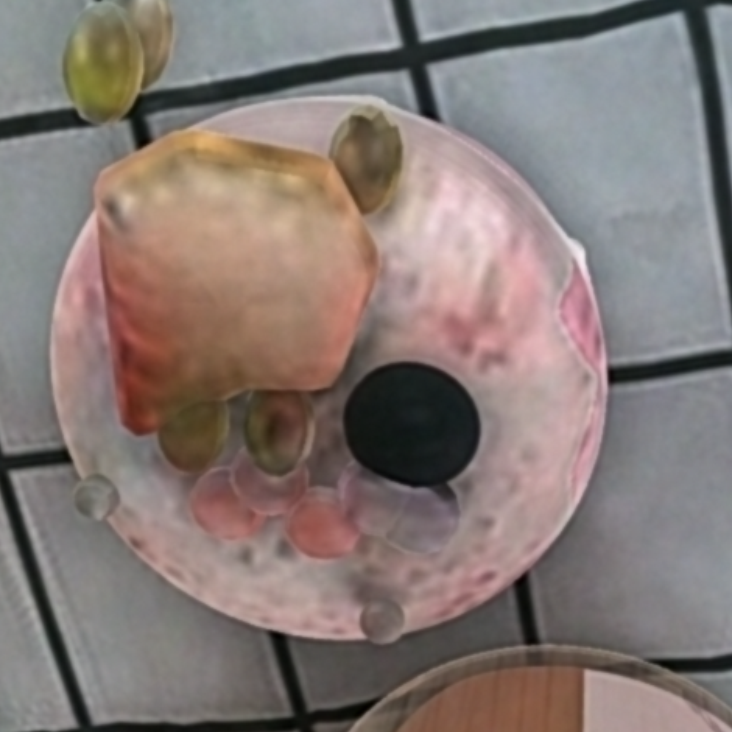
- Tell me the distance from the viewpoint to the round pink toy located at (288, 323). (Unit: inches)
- I'd estimate 5.0 inches.
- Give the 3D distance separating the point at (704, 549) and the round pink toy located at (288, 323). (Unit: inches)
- About 3.3 inches, straight-line.
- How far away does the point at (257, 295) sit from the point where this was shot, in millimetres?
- About 125 millimetres from the camera.
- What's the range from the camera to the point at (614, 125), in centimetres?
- It's 16.4 centimetres away.
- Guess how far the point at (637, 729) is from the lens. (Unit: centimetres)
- I'd estimate 16.3 centimetres.
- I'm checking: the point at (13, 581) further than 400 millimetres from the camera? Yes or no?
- no
